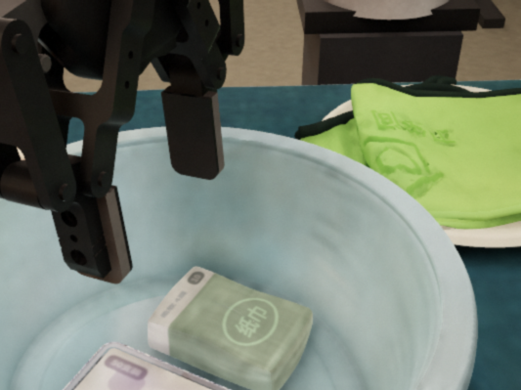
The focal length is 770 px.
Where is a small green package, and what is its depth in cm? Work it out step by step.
Location: (210, 313)
Opposite edges: (159, 304), (300, 356)
Size in pixels = sqrt((300 - 159)**2 + (356 - 304)**2) = 150 px
Actual size ~ 8.1 cm
Depth = focal length * actual size / size in pixels = 770 * 8.1 / 150 = 41.6 cm
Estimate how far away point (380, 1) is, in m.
0.742
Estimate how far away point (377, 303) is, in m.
0.396
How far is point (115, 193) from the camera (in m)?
0.251
